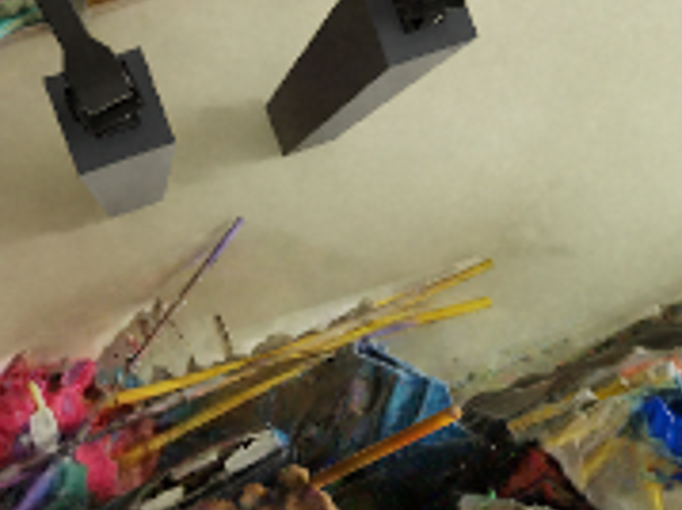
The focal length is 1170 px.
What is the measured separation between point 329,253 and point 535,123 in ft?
2.131

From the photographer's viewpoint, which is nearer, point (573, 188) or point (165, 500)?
point (165, 500)

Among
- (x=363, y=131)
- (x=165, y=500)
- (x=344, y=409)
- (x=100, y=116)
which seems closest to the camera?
(x=100, y=116)

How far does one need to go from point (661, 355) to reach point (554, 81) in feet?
3.319

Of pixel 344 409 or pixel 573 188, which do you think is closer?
pixel 344 409

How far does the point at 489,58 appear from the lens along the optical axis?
3089mm

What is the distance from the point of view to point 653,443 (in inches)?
87.15

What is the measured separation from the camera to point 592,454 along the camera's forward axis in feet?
7.450

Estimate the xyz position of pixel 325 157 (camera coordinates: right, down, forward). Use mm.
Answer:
(-38, -249, 3015)

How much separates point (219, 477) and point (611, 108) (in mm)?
1471

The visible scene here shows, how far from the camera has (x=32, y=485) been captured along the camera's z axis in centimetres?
253.9

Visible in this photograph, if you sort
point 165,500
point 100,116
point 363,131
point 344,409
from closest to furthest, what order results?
point 100,116, point 165,500, point 344,409, point 363,131

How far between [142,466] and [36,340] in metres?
0.432

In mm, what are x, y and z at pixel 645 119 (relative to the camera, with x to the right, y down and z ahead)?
(822, -364, 3156)

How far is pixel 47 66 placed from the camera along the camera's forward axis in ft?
9.538

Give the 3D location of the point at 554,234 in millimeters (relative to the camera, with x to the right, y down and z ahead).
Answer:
(568, -55, 3111)

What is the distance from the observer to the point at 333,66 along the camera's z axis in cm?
202.7

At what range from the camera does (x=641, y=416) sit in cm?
222.2

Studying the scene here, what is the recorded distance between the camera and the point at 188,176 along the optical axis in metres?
2.959

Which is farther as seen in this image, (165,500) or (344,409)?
(344,409)

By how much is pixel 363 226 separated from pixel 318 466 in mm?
632

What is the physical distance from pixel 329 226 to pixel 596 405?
3.288ft

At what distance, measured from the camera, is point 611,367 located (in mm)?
2339
